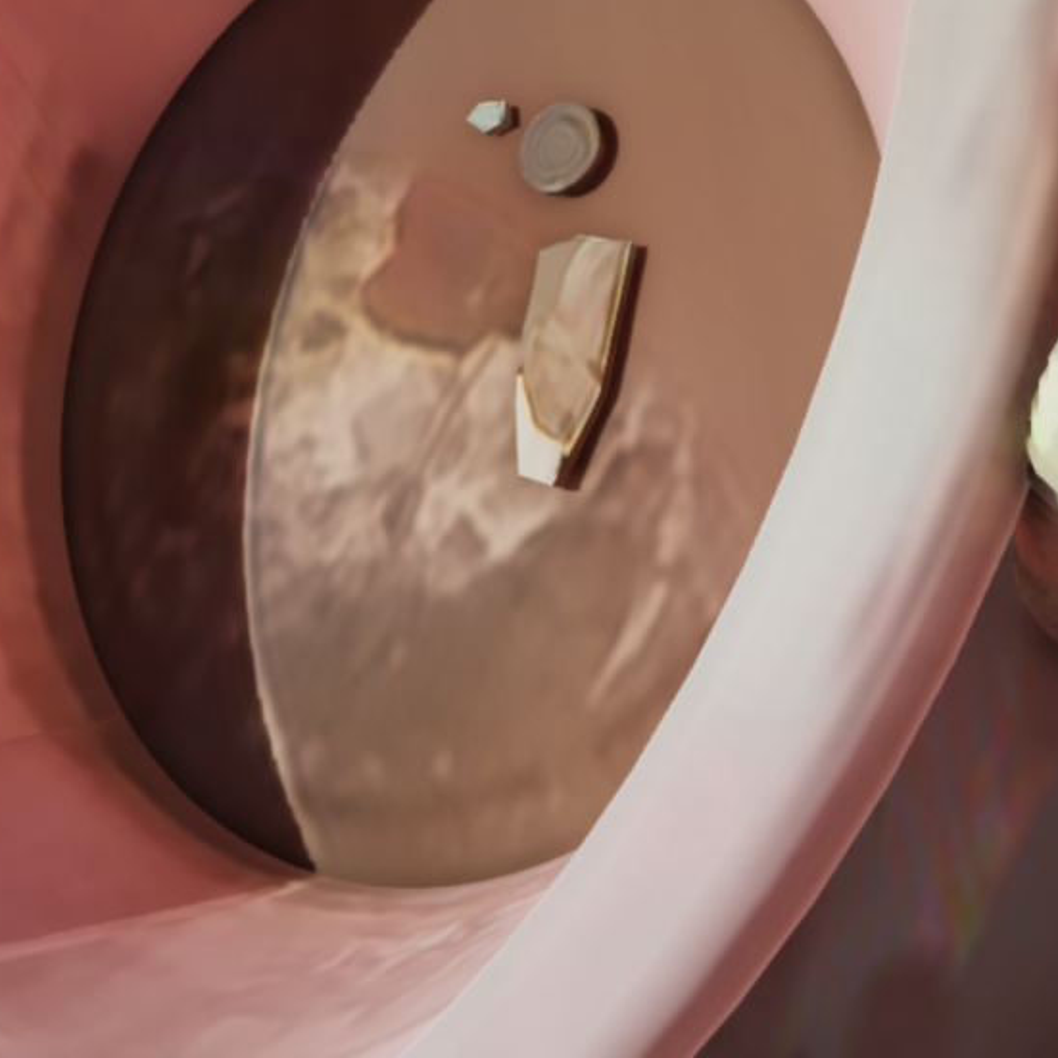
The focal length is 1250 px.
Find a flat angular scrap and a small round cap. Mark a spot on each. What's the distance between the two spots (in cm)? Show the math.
Flat angular scrap: pixel (573, 352), depth ≈ 36.2 cm
Small round cap: pixel (577, 152), depth ≈ 37.4 cm
Offset in the image plane ≈ 6.1 cm
Depth offset = 37.4 − 36.2 = 1.2 cm
Total distance = √(offset in the image plane² + depth offset²) = √(6.1² + 1.2²) = 6.2 cm
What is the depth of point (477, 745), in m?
0.371
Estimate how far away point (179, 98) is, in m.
0.488
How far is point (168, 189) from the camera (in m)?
0.484
